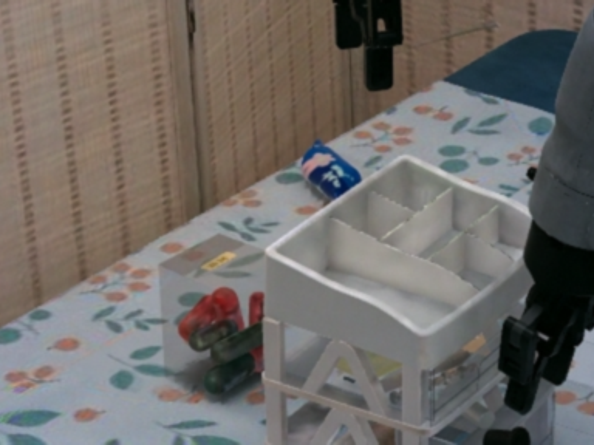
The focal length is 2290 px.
real distance pixel column 514, row 6 to the blue snack packet located at column 313, row 163 = 0.64 m
camera proximity pixel column 124, row 309 vs pixel column 118, row 249 = pixel column 124, row 309
the blue snack packet located at column 313, row 163 distance from viewpoint = 2.43 m
sensor-to-pixel column 514, row 6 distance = 2.97 m
